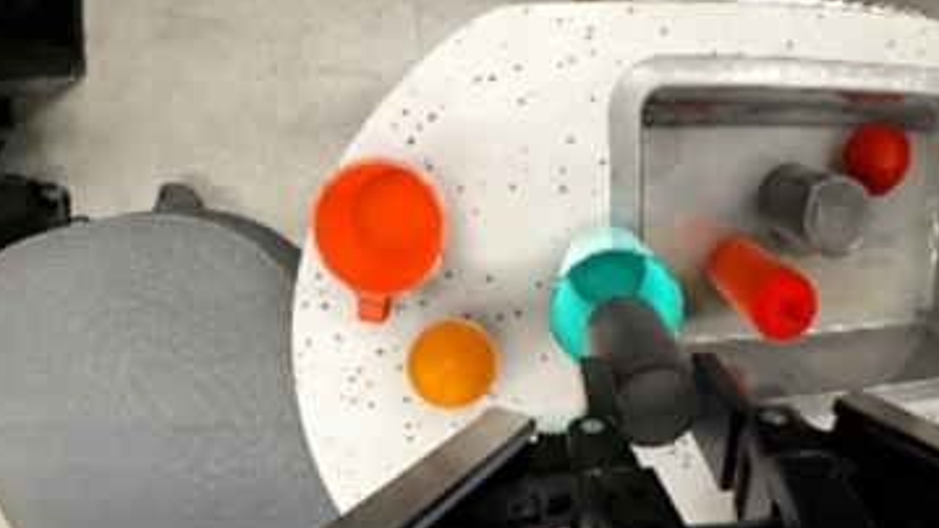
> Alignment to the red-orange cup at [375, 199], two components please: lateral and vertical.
10.3cm to the left, 3.1cm up
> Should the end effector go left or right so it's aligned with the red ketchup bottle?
right
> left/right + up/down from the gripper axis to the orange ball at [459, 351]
6.3cm to the left, 2.9cm down
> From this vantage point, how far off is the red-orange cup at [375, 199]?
about 27.5cm
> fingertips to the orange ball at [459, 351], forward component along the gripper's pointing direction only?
about 8.9cm
